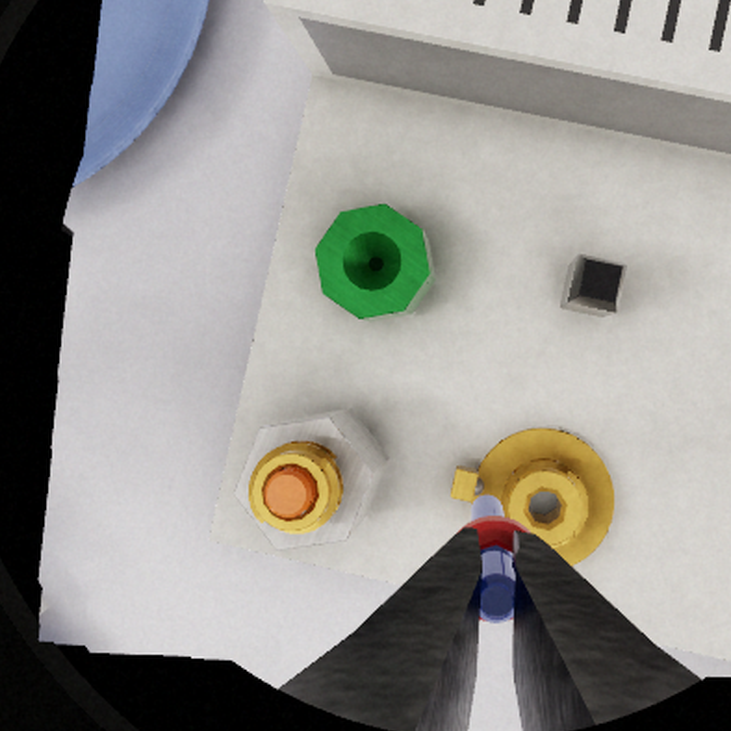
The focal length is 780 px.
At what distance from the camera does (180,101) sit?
0.307 metres

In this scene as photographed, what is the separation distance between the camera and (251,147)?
0.303m

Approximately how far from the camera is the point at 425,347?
246mm

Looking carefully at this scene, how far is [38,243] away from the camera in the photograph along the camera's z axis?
17mm

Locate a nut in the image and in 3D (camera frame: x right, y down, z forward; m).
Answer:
(366, 238), at (0.001, -0.038, 0.229)

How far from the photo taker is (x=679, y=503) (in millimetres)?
234

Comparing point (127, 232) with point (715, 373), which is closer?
point (715, 373)

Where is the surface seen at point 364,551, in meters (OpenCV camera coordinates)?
(0.001, 0.058, 0.251)

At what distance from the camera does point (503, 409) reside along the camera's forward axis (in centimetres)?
24.3

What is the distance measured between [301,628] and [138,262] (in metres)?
0.151

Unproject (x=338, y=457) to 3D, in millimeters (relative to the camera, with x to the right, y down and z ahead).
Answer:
(-6, 25, 219)

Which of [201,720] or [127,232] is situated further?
[127,232]

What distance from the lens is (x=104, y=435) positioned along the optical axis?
314 mm

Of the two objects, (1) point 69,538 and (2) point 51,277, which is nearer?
(2) point 51,277

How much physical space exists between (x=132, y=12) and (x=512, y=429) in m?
0.215

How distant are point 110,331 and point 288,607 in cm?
12.4

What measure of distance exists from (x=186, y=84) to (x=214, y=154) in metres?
0.030

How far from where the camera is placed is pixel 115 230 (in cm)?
31.3
